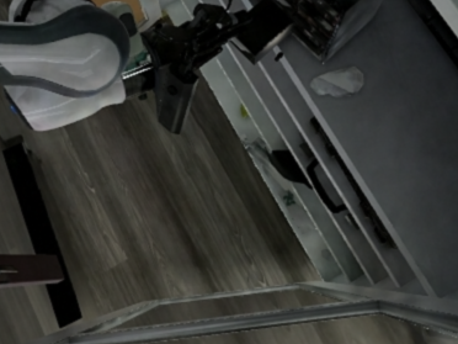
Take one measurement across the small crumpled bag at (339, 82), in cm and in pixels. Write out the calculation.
Actual span ≈ 8.8 cm
Edges: (312, 88), (362, 78)
Apparent span = √((362 − 312)² + (88 − 78)²) = 51 px
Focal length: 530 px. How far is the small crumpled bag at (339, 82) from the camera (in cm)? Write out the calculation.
Depth = focal length × actual span ÷ apparent span = 530 × 8.8 ÷ 51 = 91.5 cm
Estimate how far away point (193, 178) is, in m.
1.992
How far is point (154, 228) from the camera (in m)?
1.934
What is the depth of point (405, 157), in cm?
86.0
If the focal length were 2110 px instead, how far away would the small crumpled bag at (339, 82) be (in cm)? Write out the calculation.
Depth = focal length × actual span ÷ apparent span = 2110 × 8.8 ÷ 51 = 364.1 cm
